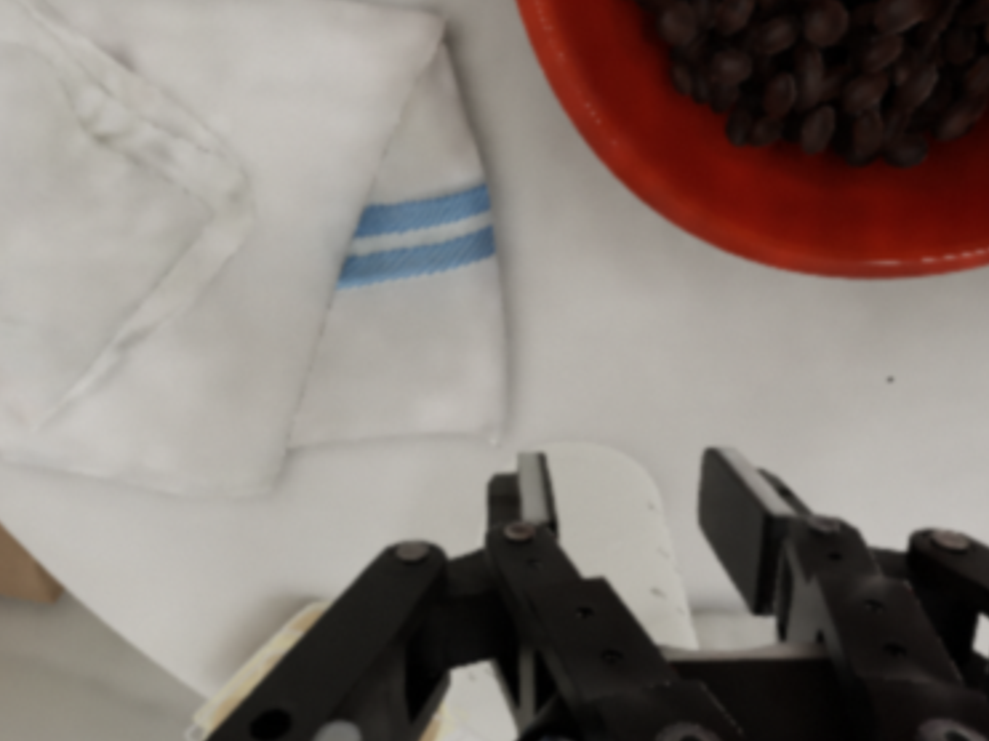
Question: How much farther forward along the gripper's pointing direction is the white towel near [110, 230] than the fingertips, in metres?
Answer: 0.072 metres

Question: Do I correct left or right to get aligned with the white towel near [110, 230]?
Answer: left

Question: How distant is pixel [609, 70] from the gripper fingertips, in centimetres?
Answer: 9.3 centimetres

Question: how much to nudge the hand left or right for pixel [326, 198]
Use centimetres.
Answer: left 7.9 centimetres

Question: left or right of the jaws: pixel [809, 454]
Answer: right

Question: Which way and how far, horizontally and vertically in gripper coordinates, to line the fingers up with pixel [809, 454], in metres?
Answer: right 0.087 metres, then down 0.029 metres

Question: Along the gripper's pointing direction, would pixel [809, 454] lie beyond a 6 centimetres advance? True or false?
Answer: true

